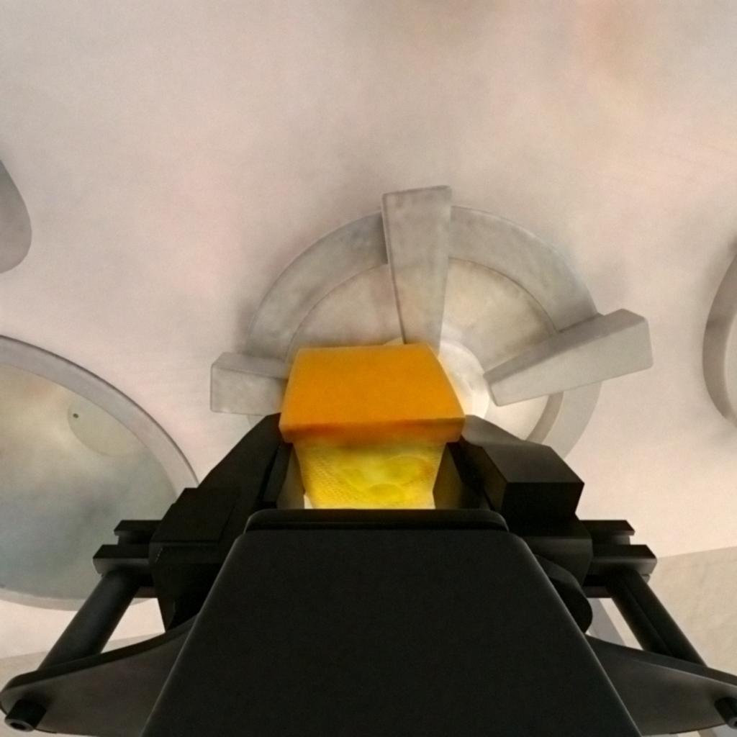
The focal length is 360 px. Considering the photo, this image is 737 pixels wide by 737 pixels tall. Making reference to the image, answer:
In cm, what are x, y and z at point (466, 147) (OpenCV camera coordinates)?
(2.8, -6.4, 10.3)

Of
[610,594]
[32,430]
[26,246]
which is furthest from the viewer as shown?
[32,430]

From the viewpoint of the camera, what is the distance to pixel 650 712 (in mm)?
49

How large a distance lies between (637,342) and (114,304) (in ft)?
0.551

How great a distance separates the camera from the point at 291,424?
7.7 centimetres

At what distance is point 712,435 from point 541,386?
3.82 inches

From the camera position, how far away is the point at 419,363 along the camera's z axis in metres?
0.092

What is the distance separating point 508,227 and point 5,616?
1.039 ft

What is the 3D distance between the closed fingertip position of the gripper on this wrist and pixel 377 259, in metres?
0.053

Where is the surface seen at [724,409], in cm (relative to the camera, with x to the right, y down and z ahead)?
(13.7, 1.6, 13.7)

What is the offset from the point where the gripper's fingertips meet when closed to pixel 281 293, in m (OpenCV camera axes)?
(-0.028, -0.044, 0.005)

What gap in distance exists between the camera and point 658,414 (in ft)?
0.470

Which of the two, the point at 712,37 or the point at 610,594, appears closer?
the point at 610,594

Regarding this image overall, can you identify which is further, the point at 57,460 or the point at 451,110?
the point at 57,460

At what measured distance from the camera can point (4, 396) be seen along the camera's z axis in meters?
0.189

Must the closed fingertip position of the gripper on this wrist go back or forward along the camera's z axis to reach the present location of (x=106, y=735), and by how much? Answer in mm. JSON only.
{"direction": "back", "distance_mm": 56}

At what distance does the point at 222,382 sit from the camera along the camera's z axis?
10.9cm

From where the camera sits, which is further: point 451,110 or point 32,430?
point 32,430

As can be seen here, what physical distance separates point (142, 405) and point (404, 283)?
114mm

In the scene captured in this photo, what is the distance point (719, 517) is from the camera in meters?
0.168

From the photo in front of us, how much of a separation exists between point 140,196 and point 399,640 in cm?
13.1

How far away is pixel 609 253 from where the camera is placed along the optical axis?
0.382 feet

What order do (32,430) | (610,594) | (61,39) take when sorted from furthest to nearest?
(32,430) > (61,39) > (610,594)

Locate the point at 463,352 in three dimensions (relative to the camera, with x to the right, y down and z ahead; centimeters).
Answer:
(3.2, -0.5, 12.1)

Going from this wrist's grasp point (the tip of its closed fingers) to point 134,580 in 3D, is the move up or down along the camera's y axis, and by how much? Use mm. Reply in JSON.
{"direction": "down", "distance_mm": 18}

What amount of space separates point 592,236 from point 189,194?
0.127 metres

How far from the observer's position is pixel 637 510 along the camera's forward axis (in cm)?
16.6
